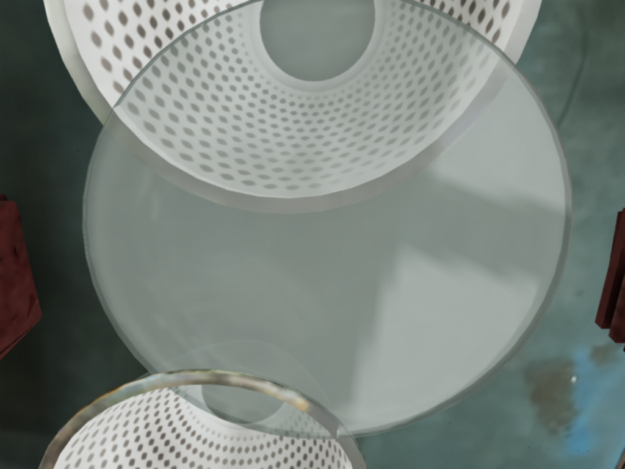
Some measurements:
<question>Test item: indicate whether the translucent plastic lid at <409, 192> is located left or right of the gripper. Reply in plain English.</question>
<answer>To reach the translucent plastic lid at <409, 192>, the hand has to go right.</answer>
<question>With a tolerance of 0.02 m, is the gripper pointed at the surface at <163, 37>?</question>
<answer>no</answer>
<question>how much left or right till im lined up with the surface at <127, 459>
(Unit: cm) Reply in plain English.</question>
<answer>Lining my fingers up with the surface at <127, 459> takes a sideways move of 5.2 cm left.</answer>
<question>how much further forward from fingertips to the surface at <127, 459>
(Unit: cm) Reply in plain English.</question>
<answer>The approach-axis offset between the TCP and the surface at <127, 459> is 2.9 cm.</answer>
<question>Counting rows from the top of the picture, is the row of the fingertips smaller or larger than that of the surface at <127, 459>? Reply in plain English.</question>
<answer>The row number is smaller for the fingertips.</answer>
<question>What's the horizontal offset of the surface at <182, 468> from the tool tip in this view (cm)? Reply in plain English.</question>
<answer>The off-center distance of the surface at <182, 468> from the gripper centerline is 4.0 cm left.</answer>
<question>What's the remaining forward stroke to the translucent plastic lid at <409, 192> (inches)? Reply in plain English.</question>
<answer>Projected onto the approach axis, the distance from the fingertips to the translucent plastic lid at <409, 192> comes to 0.3 in.</answer>
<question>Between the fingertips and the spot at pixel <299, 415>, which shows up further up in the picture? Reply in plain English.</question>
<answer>The fingertips are further up in the picture.</answer>
